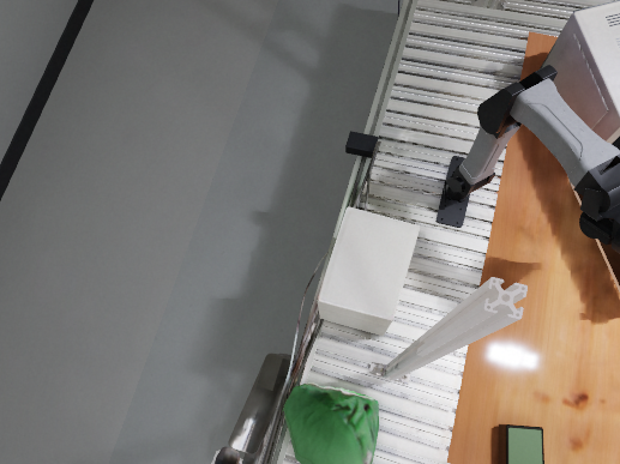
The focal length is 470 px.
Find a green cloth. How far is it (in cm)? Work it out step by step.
Location: (330, 420)
Edge pixels: (292, 445), (371, 462)
Span in pixels = √((371 - 292)² + (462 - 445)²) = 81 px
Real span ≈ 18.5 cm
Distance = focal length × real span / span in pixels = 470 × 18.5 / 81 = 107.3 cm
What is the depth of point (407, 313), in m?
1.199
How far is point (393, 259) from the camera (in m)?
1.026
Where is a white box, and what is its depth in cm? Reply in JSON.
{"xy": [343, 294], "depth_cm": 102.0}
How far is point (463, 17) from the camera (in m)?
1.394
